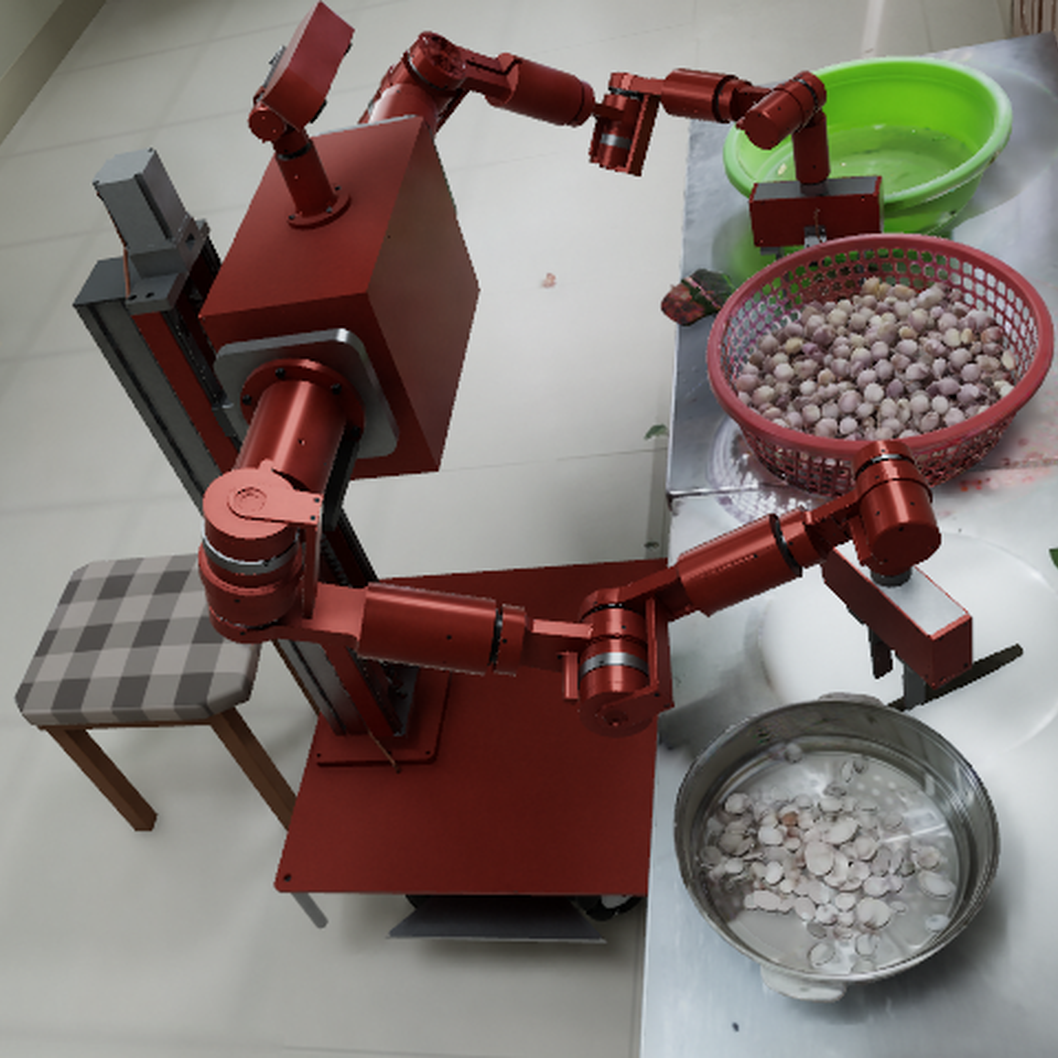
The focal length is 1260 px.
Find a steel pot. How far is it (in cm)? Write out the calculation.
Pixel: (898, 783)
Endpoints: (696, 908), (973, 770)
Apparent span = sqrt((973 - 696)^2 + (908 - 770)^2) = 309 px
Actual span: about 28.2 cm
Depth = focal length * actual span / apparent span = 1260 * 28.2 / 309 = 115.0 cm
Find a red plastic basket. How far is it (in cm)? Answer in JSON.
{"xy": [763, 430], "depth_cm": 141.6}
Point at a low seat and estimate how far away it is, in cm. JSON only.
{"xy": [117, 633], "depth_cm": 196.5}
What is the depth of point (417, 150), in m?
1.281
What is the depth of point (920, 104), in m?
1.886
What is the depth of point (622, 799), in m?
1.685
